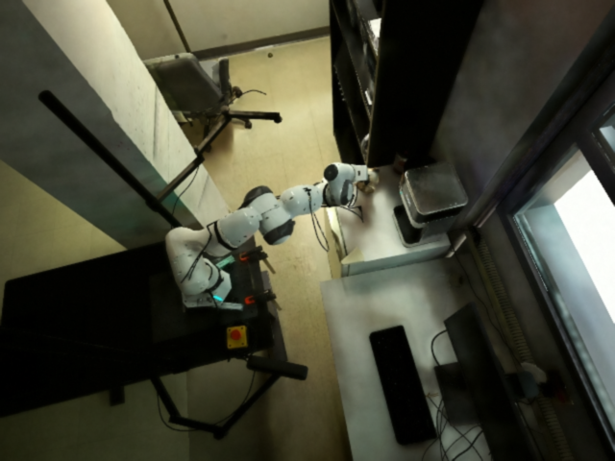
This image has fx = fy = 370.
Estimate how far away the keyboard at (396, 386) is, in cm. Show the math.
True size ≈ 16.4 cm
Endpoints: (383, 390), (420, 380)
Size in the image = √((420 − 383)² + (390 − 380)²) = 38 px
Depth = focal length × true size ÷ size in the image = 370 × 16.4 ÷ 38 = 159.7 cm
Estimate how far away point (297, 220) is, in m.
2.734
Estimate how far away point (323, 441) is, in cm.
214.8
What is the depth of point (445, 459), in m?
1.480
